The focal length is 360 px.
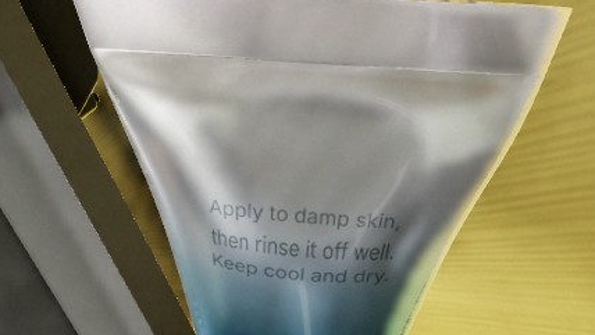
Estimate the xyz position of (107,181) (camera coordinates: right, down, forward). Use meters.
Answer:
(-0.081, 0.007, 0.154)

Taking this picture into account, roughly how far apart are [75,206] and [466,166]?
0.518 ft

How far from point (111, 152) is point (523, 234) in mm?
458

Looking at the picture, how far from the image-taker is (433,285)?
0.206 metres

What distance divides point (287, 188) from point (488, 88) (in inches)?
1.05

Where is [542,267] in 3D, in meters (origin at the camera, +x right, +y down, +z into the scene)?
(0.114, 0.048, 0.163)

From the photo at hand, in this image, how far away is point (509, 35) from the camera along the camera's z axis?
0.042m

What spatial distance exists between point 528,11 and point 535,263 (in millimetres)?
163

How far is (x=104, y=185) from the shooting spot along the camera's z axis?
0.153 metres

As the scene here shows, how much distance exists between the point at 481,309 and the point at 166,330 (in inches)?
6.51

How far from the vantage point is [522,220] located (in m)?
0.163

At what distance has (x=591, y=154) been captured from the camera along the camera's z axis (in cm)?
13.9

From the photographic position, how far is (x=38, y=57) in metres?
0.149

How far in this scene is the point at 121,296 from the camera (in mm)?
162

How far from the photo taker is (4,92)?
0.154 meters

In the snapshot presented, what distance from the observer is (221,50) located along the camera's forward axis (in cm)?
4.5

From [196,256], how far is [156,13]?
3.3cm

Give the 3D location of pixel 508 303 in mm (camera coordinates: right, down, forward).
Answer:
(109, 72, 179)
